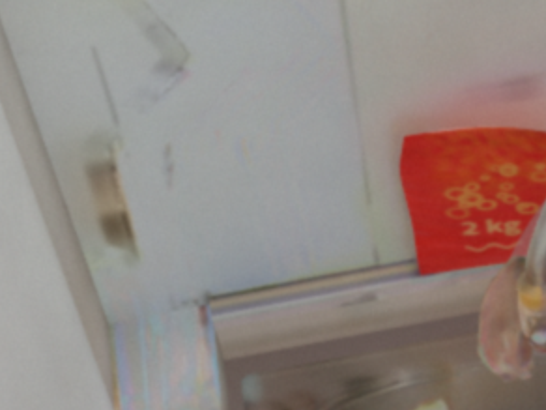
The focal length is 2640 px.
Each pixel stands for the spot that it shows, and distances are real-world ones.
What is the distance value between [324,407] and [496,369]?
27.6 cm

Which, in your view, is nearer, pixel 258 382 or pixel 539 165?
pixel 539 165

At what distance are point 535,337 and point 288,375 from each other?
1.233ft

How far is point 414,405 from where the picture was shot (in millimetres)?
2477

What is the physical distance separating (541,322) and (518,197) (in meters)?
0.191

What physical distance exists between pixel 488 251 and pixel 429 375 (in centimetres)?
13.5

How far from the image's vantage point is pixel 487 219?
2.348m

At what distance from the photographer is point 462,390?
246.8 centimetres

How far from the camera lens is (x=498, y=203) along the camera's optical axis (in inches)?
91.40

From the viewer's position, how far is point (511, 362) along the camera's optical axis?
7.282 feet

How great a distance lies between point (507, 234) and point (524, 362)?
0.595 ft

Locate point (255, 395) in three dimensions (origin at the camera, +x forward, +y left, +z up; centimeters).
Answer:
(245.8, 1.7, -17.7)

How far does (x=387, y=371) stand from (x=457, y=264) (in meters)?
0.121

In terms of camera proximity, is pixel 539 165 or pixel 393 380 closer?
pixel 539 165

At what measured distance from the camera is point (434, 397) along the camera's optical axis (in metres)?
2.472

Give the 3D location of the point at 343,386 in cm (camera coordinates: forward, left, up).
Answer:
(244.9, -6.5, -16.8)

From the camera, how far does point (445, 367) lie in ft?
8.022

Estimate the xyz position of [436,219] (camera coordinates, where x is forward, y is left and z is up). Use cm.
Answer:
(235.2, -14.5, -1.3)

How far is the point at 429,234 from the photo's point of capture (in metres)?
2.377

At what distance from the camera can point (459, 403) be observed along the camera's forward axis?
97.70 inches
